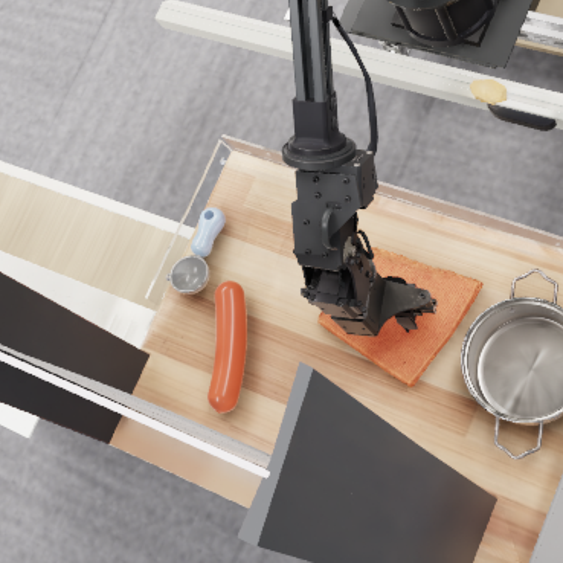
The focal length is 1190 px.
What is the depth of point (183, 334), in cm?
106.5
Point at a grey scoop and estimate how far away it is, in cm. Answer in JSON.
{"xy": [212, 218], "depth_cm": 107.3}
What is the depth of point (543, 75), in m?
1.697
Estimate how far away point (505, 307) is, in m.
0.944
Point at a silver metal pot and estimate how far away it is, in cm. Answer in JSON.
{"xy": [525, 376], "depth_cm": 94.6}
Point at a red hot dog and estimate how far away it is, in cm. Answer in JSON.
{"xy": [226, 402], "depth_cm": 100.3}
